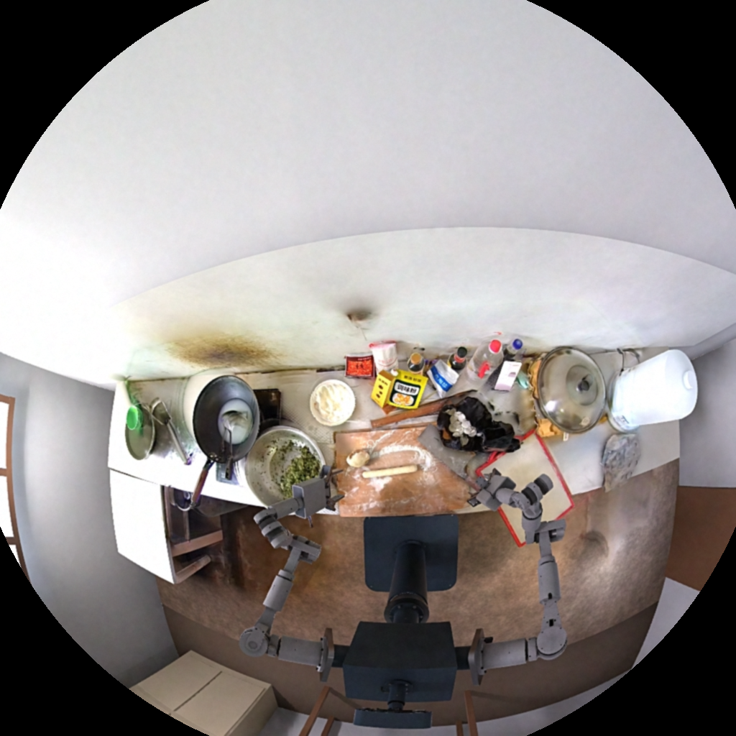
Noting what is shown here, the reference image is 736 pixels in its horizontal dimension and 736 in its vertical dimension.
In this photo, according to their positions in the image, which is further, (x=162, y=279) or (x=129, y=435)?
(x=129, y=435)

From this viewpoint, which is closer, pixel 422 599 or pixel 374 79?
pixel 374 79

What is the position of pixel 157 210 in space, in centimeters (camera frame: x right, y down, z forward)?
(-32.4, -24.2, 28.7)

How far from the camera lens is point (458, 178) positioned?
0.29m

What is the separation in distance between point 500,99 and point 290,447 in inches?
45.98

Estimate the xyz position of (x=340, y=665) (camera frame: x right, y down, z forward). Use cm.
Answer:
(-7.4, 80.0, 42.8)

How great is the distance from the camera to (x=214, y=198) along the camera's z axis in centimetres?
29.8

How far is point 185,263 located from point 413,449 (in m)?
0.90

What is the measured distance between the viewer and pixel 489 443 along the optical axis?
2.725ft

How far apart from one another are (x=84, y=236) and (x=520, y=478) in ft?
4.65

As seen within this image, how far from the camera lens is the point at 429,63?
0.466 ft

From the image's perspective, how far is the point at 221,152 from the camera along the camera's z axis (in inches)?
9.00

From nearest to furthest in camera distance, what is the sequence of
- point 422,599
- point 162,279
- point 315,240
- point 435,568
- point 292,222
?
point 292,222 < point 315,240 < point 162,279 < point 422,599 < point 435,568

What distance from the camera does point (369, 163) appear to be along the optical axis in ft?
0.90

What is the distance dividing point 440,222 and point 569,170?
0.22m

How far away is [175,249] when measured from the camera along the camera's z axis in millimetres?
382

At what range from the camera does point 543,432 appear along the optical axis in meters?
0.86
